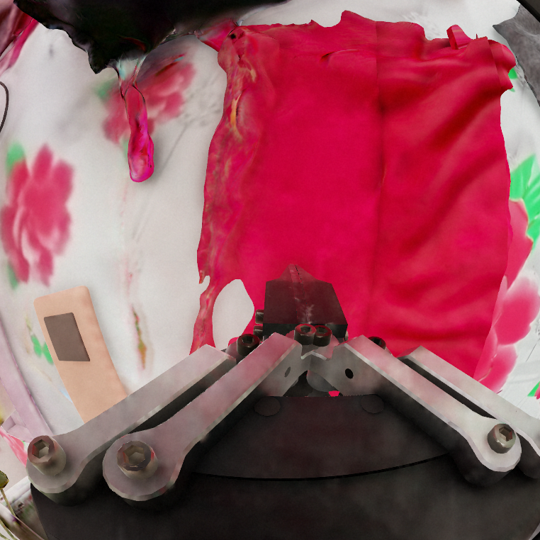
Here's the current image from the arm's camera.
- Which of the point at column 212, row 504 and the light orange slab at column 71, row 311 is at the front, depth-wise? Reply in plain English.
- Of the point at column 212, row 504 and the light orange slab at column 71, row 311, nearest the camera position is the point at column 212, row 504.
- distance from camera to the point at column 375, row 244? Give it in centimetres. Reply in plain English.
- The z-distance from the camera to the point at column 375, row 244 is 12.9 centimetres.
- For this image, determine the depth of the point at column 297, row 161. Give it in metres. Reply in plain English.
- The distance from the camera to the point at column 297, row 161 is 0.131 metres.
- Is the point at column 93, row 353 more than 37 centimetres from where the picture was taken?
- No
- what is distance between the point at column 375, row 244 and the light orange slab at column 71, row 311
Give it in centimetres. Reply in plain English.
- The real-world distance between the point at column 375, row 244 and the light orange slab at column 71, row 311 is approximately 20.5 centimetres.
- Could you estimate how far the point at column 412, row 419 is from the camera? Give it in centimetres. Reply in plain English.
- The depth of the point at column 412, row 419 is 3.6 centimetres.
